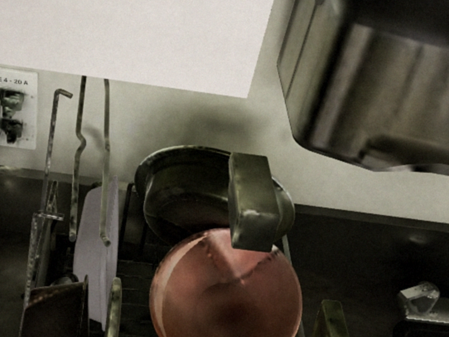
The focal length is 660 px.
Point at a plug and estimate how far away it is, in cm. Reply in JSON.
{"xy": [15, 105], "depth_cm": 79.0}
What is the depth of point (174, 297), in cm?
70.1
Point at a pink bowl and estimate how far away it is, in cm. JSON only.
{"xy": [216, 309], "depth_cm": 70.5}
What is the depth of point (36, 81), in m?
0.797
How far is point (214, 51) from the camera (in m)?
0.410
